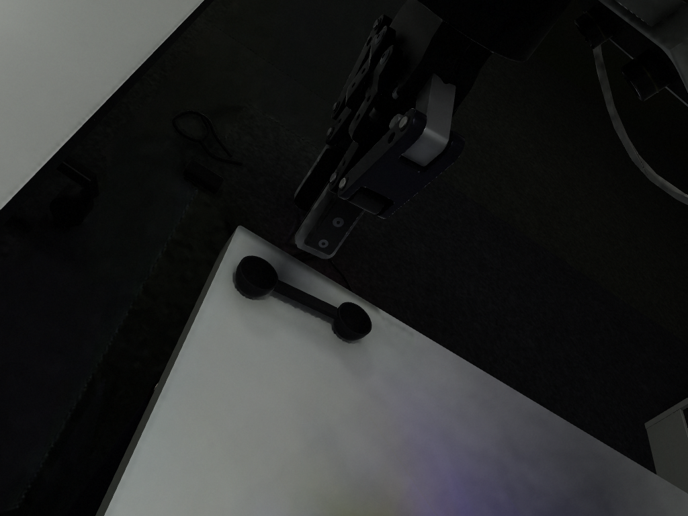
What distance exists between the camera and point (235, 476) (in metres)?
0.321

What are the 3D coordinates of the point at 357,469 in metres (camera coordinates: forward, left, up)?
(0.363, -0.007, -0.108)

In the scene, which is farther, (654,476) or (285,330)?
(654,476)

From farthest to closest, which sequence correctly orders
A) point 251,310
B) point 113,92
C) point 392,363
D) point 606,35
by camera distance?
1. point 113,92
2. point 392,363
3. point 251,310
4. point 606,35

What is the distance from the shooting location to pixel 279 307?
1.334 feet

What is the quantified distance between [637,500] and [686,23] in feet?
1.117

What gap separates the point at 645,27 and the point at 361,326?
0.225 meters

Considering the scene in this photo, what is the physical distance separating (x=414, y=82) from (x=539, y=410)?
28.4 cm

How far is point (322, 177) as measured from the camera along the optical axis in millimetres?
372

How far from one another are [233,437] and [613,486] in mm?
282

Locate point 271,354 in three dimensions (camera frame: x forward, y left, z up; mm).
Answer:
(380, 39, -52)

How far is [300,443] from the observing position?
35.3 cm

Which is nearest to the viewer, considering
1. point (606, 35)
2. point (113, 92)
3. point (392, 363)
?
point (606, 35)

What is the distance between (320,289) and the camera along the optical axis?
43.7 cm

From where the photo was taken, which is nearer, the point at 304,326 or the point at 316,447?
the point at 316,447

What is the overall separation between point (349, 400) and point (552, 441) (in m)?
0.163

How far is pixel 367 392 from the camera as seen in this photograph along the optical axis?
0.403 meters

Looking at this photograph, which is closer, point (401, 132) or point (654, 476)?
point (401, 132)

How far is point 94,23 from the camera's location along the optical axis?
0.514 meters

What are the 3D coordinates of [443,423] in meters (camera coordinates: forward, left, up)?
(0.422, -0.059, -0.098)

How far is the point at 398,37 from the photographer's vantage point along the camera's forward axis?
0.325 m

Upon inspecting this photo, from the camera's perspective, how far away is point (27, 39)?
0.461 meters

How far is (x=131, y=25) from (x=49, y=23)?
2.74 inches
